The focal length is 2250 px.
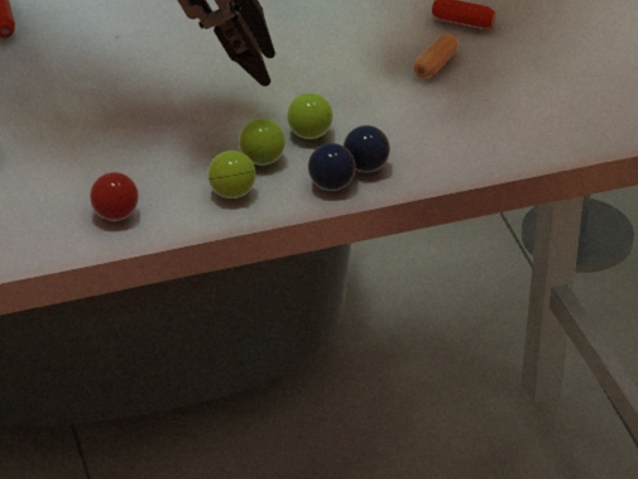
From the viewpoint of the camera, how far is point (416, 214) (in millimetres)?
1642

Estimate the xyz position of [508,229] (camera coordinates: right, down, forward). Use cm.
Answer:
(23.7, -1.3, 282.3)

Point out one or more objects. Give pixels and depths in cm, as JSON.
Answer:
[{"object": "green ball", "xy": [316, 109], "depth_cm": 167.0}, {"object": "short orange stick", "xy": [442, 47], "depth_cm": 176.4}, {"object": "red stick", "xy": [456, 13], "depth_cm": 181.1}, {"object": "red ball", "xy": [111, 199], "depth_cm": 158.6}, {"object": "blue ball", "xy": [329, 168], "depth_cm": 161.9}]

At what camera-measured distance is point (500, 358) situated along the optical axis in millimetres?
2628

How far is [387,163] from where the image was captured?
5.477 ft

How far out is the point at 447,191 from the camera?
1.643 meters

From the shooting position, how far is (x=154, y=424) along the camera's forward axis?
2529mm

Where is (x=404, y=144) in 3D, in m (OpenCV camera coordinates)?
(0.064, -0.071, 1.689)

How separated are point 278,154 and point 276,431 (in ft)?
2.998

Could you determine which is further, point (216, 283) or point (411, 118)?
point (216, 283)

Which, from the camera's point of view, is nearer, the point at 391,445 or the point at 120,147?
the point at 120,147

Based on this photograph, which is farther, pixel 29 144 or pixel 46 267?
pixel 29 144

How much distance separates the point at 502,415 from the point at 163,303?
433mm

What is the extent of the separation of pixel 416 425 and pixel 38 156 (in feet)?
3.152

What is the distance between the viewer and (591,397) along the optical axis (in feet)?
8.454

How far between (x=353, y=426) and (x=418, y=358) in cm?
14.2

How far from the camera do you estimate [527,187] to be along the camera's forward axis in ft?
5.458

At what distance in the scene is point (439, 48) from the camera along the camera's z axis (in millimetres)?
1761
